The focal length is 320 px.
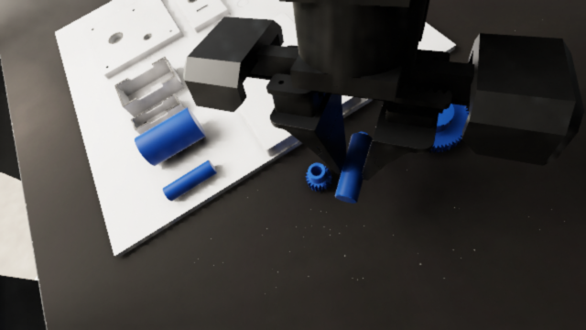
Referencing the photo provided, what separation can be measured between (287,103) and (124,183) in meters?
0.23

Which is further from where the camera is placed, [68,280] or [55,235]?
[55,235]

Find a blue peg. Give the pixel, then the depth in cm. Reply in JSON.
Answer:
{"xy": [351, 186], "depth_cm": 22.0}

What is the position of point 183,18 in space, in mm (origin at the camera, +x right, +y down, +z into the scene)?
(-146, -194, 427)

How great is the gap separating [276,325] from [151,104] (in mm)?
268

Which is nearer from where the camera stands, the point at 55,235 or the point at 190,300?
the point at 190,300

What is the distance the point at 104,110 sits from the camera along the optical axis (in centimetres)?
37.8

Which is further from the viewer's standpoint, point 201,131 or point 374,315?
point 201,131

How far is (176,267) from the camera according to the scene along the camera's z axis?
281mm

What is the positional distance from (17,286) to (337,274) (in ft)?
1.10

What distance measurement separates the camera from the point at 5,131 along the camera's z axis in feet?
1.90

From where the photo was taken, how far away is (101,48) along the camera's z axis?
420 mm

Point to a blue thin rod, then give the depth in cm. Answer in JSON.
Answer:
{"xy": [196, 180], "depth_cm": 29.6}

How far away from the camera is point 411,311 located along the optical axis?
0.23 m

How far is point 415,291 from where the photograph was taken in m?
0.24

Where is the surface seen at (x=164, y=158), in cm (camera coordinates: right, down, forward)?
(-12.5, -0.7, 31.2)

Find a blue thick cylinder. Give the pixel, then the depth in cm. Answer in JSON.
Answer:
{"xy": [174, 129], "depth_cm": 30.2}

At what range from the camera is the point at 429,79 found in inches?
5.98

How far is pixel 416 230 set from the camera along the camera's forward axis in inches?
10.04

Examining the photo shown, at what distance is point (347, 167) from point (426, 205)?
3.35 inches
